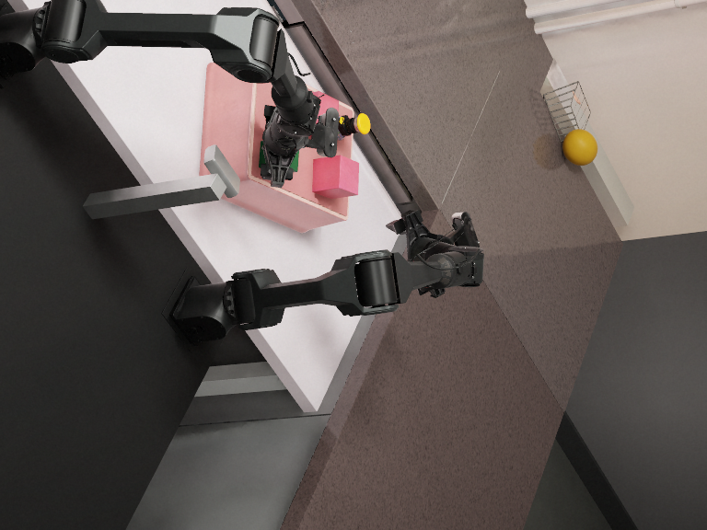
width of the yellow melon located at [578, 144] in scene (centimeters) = 8
